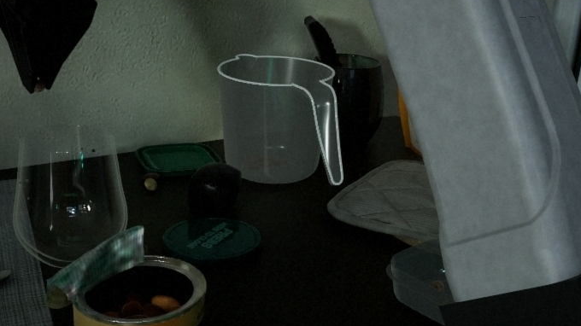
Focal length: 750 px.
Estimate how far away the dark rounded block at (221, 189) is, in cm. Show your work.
Actual span: about 5.4 cm
Edges: (187, 189), (240, 189)
Span in the image = 240 - 187 = 53 px
Depth = focal length * actual span / span in the image = 750 * 5.4 / 53 = 76.4 cm
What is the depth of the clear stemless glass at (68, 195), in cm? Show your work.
Actual span: about 8.3 cm
Edges: (15, 195), (124, 195)
Span in the image = 124 - 15 = 109 px
Depth = focal length * actual span / span in the image = 750 * 8.3 / 109 = 57.1 cm
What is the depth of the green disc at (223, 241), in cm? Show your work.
Actual span: about 8.7 cm
Edges: (163, 241), (261, 241)
Span in the image = 261 - 163 = 98 px
Depth = focal length * actual span / span in the image = 750 * 8.7 / 98 = 66.6 cm
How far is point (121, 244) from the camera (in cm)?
50.5
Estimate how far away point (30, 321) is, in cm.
54.6
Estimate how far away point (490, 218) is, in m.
0.266
